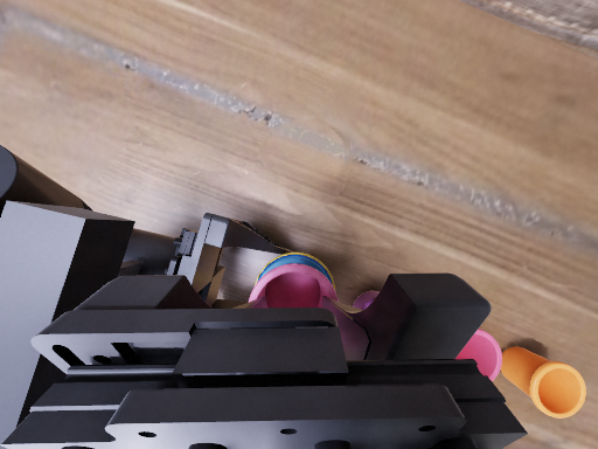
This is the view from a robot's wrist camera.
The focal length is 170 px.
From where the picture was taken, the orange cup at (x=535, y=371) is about 194 millimeters away.
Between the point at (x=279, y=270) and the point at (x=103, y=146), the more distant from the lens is the point at (x=103, y=146).
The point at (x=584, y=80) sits 243 millimeters from the camera.
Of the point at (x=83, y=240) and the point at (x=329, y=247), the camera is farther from the point at (x=329, y=247).
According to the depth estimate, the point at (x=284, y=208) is 233 millimeters from the camera.
